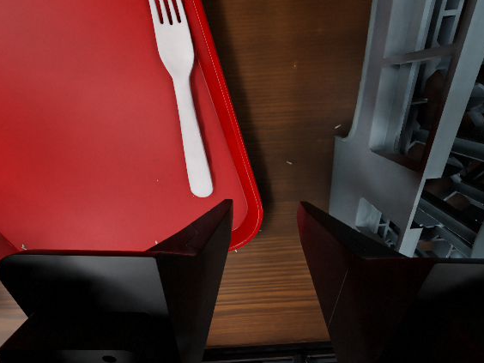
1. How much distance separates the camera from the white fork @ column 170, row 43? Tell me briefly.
Around 6.0 in.
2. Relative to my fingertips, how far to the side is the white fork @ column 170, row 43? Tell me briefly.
Maybe 2.6 in to the left.
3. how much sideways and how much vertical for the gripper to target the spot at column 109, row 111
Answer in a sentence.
Move 5.0 in to the left and 1.6 in up.
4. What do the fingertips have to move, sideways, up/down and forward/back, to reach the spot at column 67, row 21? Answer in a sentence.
Move 5.4 in to the left, 3.9 in up and 3.7 in forward.
